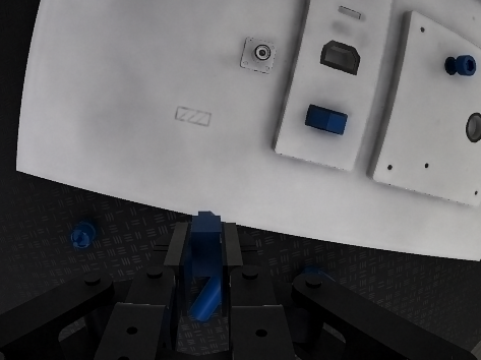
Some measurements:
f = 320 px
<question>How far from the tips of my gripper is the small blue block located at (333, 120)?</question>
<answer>~0.089 metres</answer>
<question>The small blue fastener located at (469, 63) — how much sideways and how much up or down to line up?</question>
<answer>Right by 0.161 metres, then up by 0.091 metres</answer>
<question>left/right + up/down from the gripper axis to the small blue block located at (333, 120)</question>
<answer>Right by 0.064 metres, then up by 0.051 metres</answer>
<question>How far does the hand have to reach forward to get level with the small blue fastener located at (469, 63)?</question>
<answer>~0.039 metres</answer>
